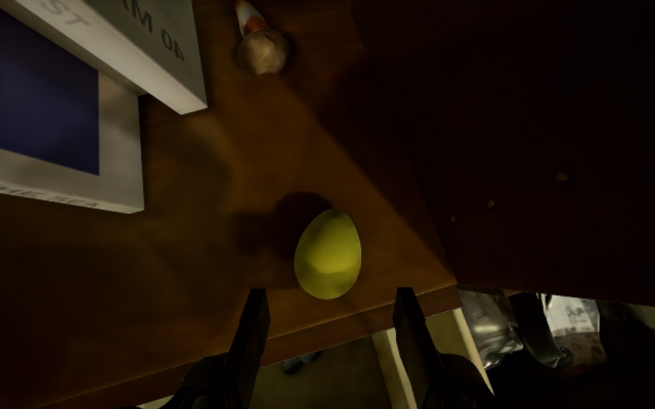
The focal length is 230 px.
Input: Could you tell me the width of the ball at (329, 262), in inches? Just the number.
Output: 1.4
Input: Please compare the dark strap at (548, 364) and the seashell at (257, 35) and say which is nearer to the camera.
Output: seashell
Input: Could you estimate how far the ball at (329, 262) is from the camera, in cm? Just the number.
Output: 11.1
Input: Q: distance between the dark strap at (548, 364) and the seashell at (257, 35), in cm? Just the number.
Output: 45.5
